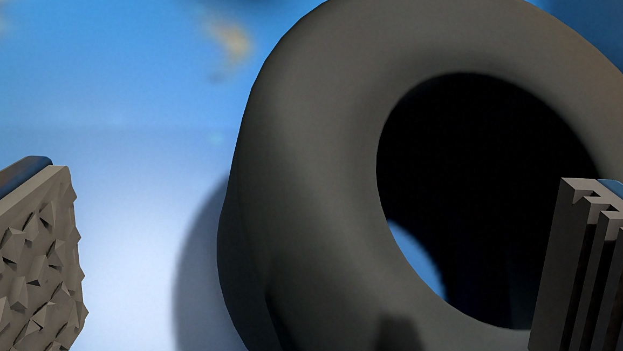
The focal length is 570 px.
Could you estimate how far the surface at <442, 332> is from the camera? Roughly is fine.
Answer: 4 in
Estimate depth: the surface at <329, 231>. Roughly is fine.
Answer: 4 in
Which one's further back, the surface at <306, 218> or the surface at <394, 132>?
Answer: The surface at <394, 132>
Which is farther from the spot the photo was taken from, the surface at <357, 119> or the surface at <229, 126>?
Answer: The surface at <229, 126>
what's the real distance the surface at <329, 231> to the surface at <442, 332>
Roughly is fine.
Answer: 1 in
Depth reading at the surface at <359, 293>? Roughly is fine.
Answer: 4 in
